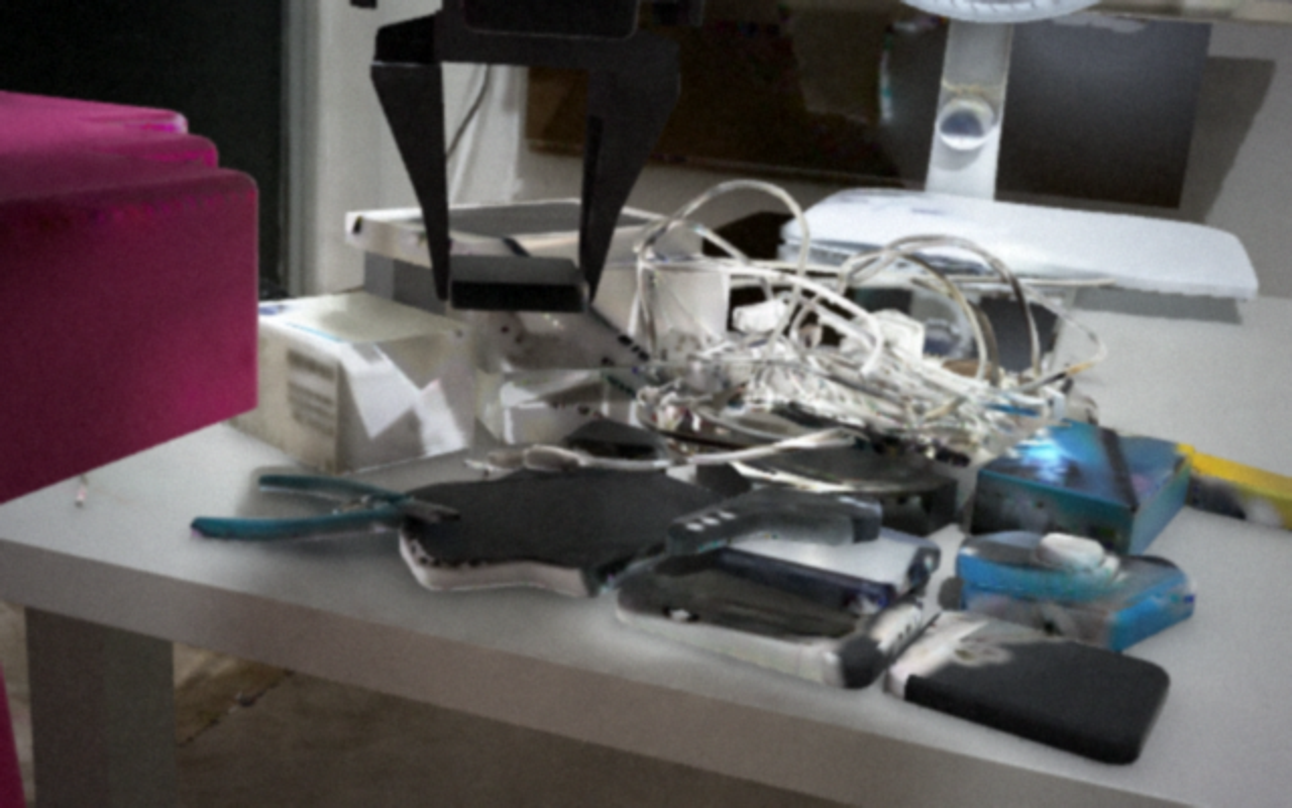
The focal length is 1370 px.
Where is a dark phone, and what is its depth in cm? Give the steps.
Pixel: (988, 689)
Edges: (904, 645), (1156, 721)
Apparent size = sqrt((1156 - 904)^2 + (721 - 645)^2) = 263 px
Physical size: about 7.6 cm
Depth = focal length * physical size / apparent size = 1370 * 7.6 / 263 = 39.6 cm
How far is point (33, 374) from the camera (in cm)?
17.8
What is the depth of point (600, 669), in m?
0.422
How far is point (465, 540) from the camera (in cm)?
48.5
